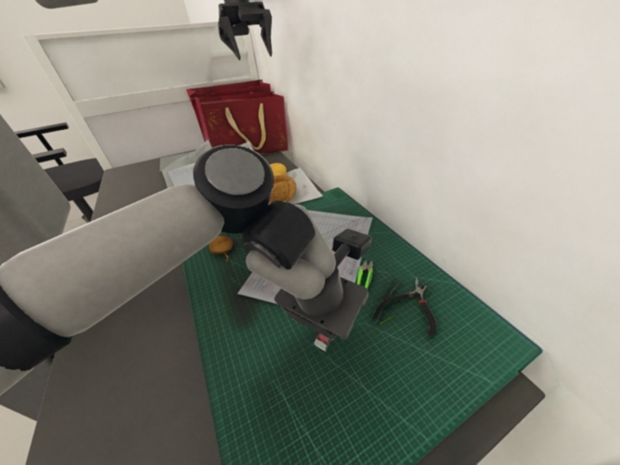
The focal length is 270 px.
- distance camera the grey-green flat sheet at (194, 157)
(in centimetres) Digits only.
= 99.4
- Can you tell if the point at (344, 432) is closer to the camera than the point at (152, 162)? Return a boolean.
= True
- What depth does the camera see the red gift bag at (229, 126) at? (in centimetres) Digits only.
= 96.9
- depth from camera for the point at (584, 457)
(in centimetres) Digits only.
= 37.3
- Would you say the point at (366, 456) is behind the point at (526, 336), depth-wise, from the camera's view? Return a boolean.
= False
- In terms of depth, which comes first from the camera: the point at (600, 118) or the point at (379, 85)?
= point at (600, 118)
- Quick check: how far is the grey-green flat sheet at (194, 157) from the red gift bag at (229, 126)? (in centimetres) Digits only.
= 16.6
